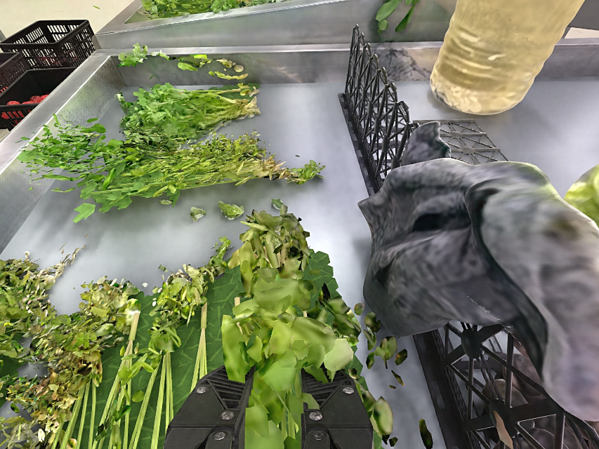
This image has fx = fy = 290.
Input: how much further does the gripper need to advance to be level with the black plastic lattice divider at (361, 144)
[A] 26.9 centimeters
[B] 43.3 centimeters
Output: A
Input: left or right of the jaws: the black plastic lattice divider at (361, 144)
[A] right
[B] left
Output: A
